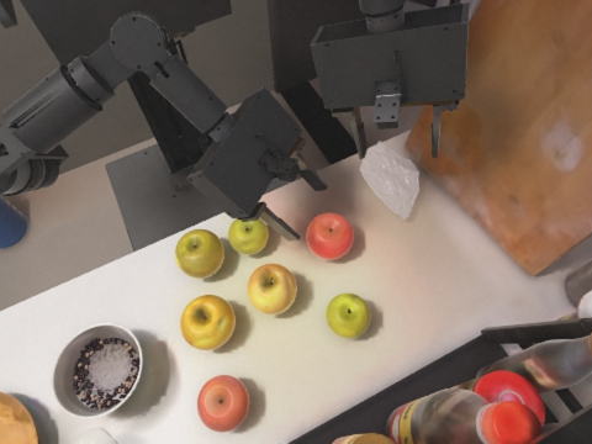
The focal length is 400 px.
> Quick one: how much further out is point 142,126 than the glass bottle near 574,360?
[a] 1369 mm [b] 550 mm [c] 2161 mm [d] 867 mm
a
> Quick one: how much further out is point 1,109 than point 100,20?
[a] 401 mm [b] 812 mm
b
> Quick one: how much further out is point 73,33 than point 556,16?
[a] 223 mm [b] 131 mm [c] 77 mm
c
> Quick one: how much further out is the red apple near 336,236 than point 556,358?
[a] 106 mm [b] 229 mm
b
> Quick one: depth of point 588,410?
[a] 137 mm [b] 249 mm
b
> Could you estimate how far the yellow apple near 278,284 is from the camera?
[a] 585 mm [b] 1095 mm [c] 3833 mm [d] 2048 mm
a
